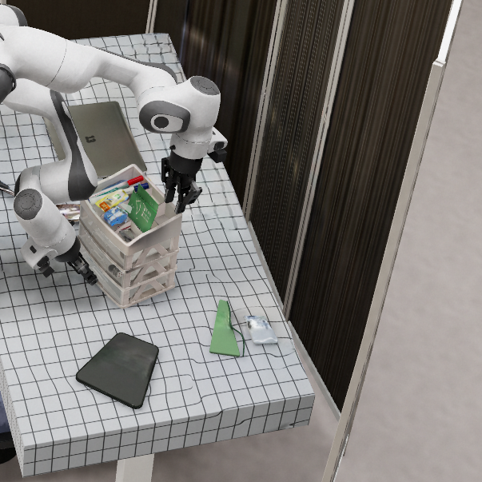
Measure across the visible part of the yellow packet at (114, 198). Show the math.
Actual size ≈ 7.2 cm
Edge pixels: (99, 207), (126, 192)
Size in the image = √((126 - 99)² + (207 - 192)²) = 31 px
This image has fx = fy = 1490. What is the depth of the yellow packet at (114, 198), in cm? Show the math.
Distance from the camera = focal length · actual size / size in the image = 1490 · 7.2 / 31 = 346.1 cm
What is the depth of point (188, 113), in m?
3.239
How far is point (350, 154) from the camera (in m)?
3.914
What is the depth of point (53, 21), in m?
4.715
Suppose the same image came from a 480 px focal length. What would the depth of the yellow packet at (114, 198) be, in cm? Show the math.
Distance from the camera = focal length · actual size / size in the image = 480 · 7.2 / 31 = 111.5 cm
